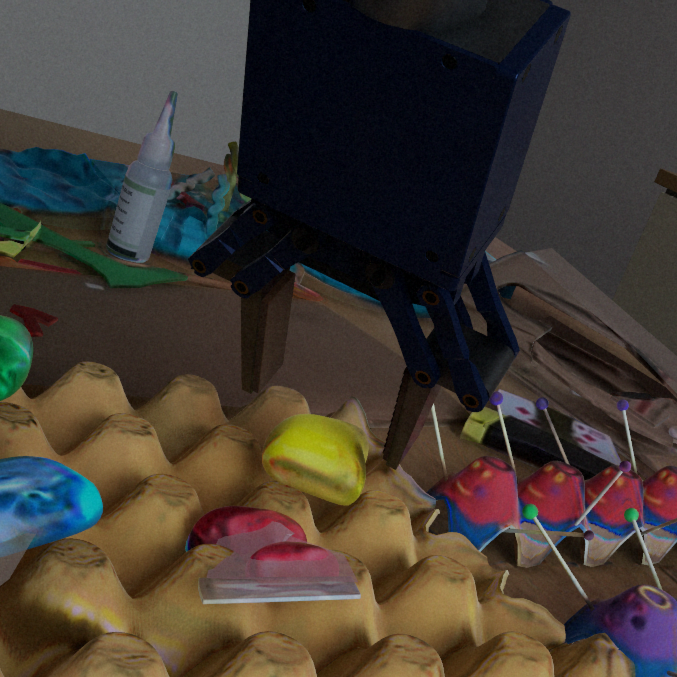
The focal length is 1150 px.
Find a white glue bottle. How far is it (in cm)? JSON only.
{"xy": [137, 203], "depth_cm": 80.7}
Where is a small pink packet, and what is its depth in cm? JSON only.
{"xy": [312, 570], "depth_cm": 38.6}
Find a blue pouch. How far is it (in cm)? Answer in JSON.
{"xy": [34, 511], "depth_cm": 35.9}
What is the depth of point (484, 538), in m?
0.544
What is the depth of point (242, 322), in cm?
43.8
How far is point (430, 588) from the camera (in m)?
0.432
